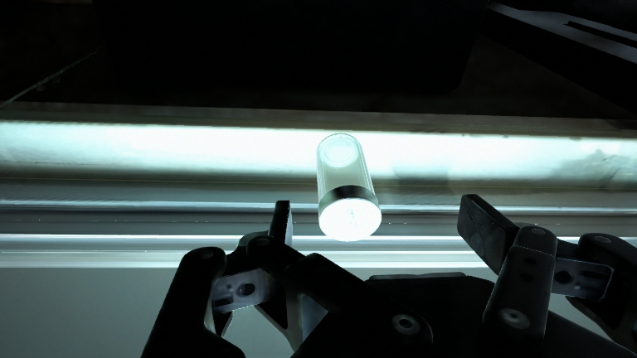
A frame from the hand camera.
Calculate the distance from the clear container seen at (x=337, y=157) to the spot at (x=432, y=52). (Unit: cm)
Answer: ~28 centimetres.
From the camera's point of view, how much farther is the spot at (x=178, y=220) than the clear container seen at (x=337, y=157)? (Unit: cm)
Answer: ~4 centimetres.
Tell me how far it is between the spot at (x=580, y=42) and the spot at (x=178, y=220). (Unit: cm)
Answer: ~52 centimetres.
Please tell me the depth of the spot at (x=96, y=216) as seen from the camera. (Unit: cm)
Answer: ~29 centimetres.
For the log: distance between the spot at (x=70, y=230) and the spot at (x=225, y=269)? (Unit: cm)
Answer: ~25 centimetres.
